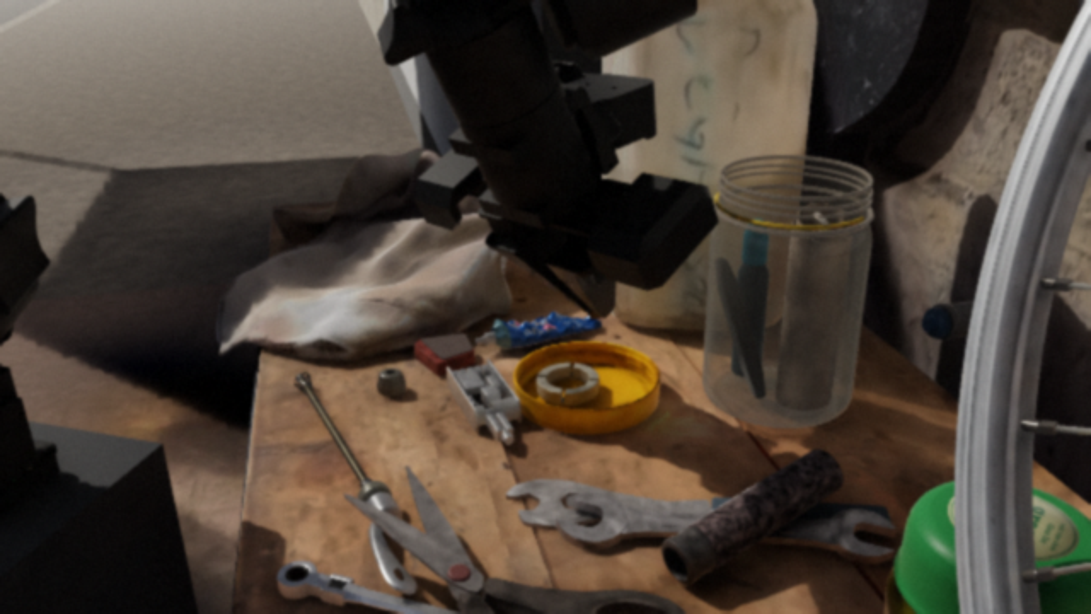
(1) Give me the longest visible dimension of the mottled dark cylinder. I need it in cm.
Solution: about 10.0 centimetres
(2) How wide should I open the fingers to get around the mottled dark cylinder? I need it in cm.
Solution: about 2.3 centimetres
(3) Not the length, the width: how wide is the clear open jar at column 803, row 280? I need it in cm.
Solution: about 8.9 centimetres
